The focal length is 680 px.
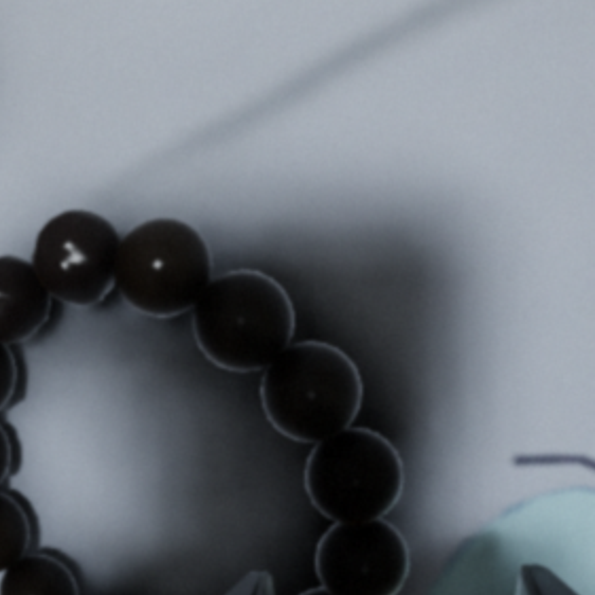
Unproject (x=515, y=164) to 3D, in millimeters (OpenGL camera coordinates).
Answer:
(35, 22, -104)

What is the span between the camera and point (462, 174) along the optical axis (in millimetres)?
105

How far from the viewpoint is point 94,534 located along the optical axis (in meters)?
0.12

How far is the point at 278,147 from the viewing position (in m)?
0.11

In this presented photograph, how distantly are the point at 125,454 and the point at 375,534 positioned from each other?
0.05 metres

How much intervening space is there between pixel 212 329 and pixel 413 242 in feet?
0.12

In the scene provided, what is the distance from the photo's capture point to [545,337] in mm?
106

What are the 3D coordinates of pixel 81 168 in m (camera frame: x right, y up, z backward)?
(-0.038, 0.023, -0.114)

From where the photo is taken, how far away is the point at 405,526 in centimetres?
11.1

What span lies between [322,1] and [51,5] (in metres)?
0.05

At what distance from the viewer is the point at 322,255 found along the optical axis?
109 millimetres

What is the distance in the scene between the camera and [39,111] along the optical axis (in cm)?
11.4

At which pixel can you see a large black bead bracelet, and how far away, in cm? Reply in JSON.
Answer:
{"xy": [149, 272], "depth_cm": 9.7}

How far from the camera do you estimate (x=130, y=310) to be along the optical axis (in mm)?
114

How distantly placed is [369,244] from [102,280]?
0.140ft
